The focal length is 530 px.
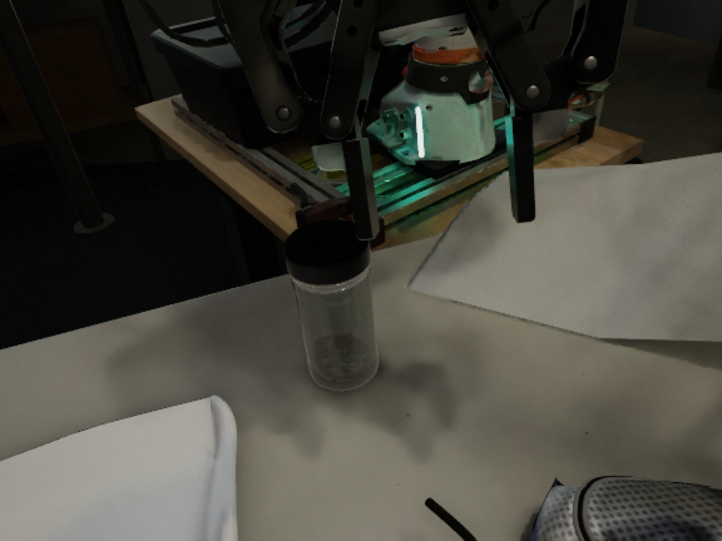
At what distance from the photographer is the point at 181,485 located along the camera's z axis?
0.298 m

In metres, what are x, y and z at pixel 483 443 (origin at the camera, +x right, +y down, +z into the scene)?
(0.070, 0.100, 0.308)

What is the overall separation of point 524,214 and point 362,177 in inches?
2.35

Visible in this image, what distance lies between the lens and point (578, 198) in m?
0.514

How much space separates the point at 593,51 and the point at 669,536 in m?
0.179

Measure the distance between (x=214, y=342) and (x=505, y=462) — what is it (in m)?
0.220

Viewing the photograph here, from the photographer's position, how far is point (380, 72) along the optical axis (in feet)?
3.216

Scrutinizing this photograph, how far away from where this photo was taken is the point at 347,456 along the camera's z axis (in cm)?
30.9

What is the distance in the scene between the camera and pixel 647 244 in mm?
436

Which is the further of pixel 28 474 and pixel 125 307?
pixel 125 307

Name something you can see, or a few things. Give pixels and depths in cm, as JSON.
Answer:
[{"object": "clear jar", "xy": [352, 336], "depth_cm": 32.1}, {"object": "black lid", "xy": [344, 253], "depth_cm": 29.3}]

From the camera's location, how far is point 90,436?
0.318 m

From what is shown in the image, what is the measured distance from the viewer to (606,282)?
41.1 centimetres

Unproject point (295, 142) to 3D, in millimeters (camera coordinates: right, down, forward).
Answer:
(-128, -250, 1034)

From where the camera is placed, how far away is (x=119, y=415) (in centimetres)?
34.7

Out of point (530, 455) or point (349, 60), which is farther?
point (530, 455)

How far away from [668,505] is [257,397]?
234mm

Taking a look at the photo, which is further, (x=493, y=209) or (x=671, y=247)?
(x=493, y=209)
